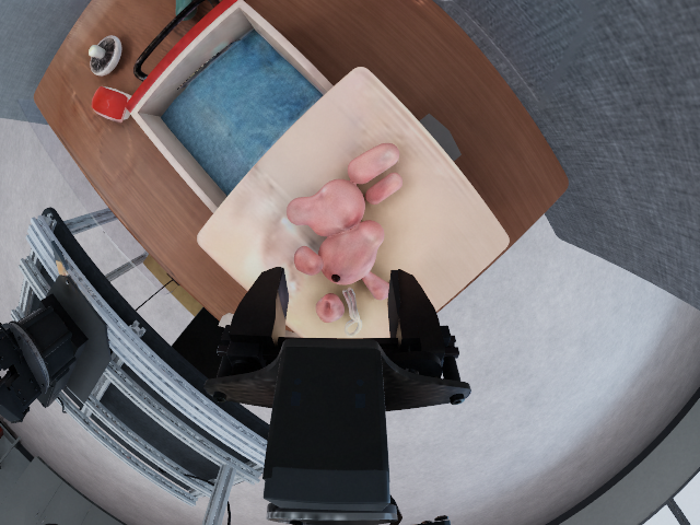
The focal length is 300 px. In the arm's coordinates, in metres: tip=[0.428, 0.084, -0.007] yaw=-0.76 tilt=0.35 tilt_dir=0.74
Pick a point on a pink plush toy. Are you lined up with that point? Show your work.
Pink plush toy: at (331, 212)
Where the gripper would land: (338, 280)
Error right in the picture ≈ -0.003 m
Error up in the picture ≈ 0.037 m
Picture right, in the arm's axes = (cos(yaw), sin(yaw)) = (cos(-0.76), sin(-0.76)) = (0.725, -0.689)
Picture up, in the arm's axes = (-sin(yaw), cos(yaw)) = (0.689, 0.725)
Move = error right × picture right + error up × picture up = -0.003 × (0.725, -0.689) + 0.037 × (0.689, 0.725) = (0.023, 0.029) m
Target = tip + move = (0.428, 0.084) + (0.023, 0.029) = (0.451, 0.113) m
Length of the move = √(0.023² + 0.029²) = 0.037 m
Lined up (within 0.02 m)? 0.037 ≥ 0.02, so no
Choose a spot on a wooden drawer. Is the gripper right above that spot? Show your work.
Wooden drawer: at (218, 32)
Where the gripper would land: (338, 280)
Error right in the picture ≈ -0.088 m
Error up in the picture ≈ 0.168 m
Picture right, in the arm's axes = (cos(yaw), sin(yaw)) = (cos(-0.76), sin(-0.76)) = (0.725, -0.689)
Picture up, in the arm's axes = (-sin(yaw), cos(yaw)) = (0.689, 0.725)
Move = error right × picture right + error up × picture up = -0.088 × (0.725, -0.689) + 0.168 × (0.689, 0.725) = (0.052, 0.182) m
Target = tip + move = (0.428, 0.084) + (0.052, 0.182) = (0.480, 0.266) m
Length of the move = √(0.052² + 0.182²) = 0.189 m
Lined up (within 0.02 m)? 0.189 ≥ 0.02, so no
